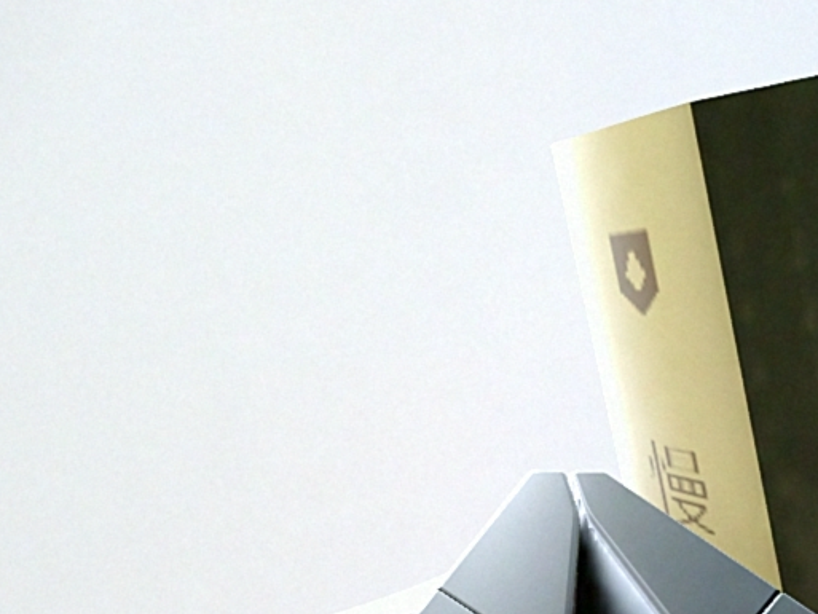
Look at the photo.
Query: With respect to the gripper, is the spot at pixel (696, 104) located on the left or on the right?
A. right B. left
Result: A
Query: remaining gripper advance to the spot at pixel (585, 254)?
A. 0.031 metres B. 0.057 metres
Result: A
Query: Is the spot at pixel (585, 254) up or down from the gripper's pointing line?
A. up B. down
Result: A
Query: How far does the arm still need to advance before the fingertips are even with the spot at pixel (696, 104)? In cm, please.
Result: 1.2 centimetres
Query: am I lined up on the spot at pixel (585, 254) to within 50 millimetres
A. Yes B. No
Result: A
